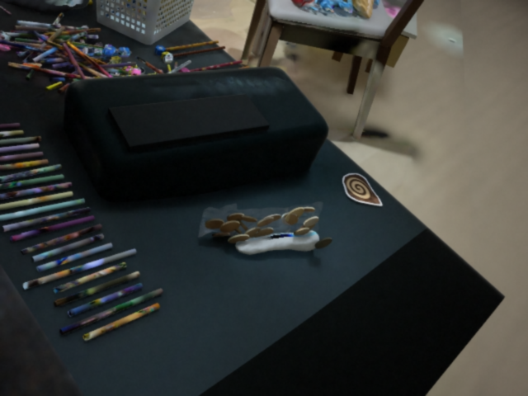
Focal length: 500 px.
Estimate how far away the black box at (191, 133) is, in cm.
90.0
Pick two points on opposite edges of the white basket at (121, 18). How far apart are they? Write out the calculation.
Physical size ≈ 23.2 cm
Edges: (97, 22), (186, 22)
Size in pixels = 186 - 97 = 89 px
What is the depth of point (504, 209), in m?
1.881
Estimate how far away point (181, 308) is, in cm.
69.0
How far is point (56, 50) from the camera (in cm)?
102.5
